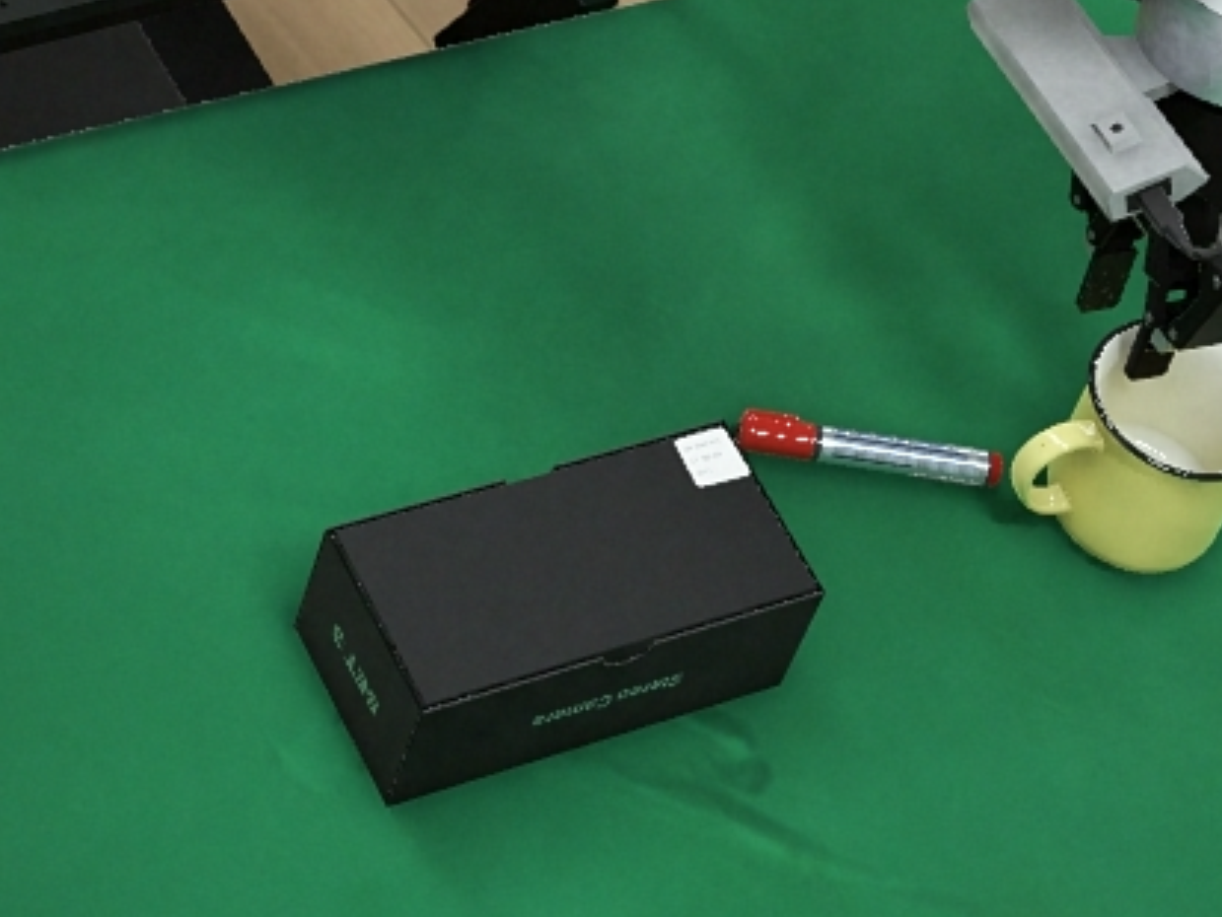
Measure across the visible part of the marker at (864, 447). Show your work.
Real span ≈ 13.1 cm
Endpoints: (736, 428), (1003, 469)
Apparent span = √((1003 − 736)² + (469 − 428)²) = 270 px
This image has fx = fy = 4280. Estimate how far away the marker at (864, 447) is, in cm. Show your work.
Distance from the camera = focal length × real span ÷ apparent span = 4280 × 13.1 ÷ 270 = 207.7 cm
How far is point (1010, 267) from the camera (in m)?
2.14
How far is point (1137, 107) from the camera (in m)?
1.85
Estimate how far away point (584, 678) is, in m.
1.84
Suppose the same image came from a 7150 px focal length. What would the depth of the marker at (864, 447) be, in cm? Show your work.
Distance from the camera = focal length × real span ÷ apparent span = 7150 × 13.1 ÷ 270 = 346.9 cm
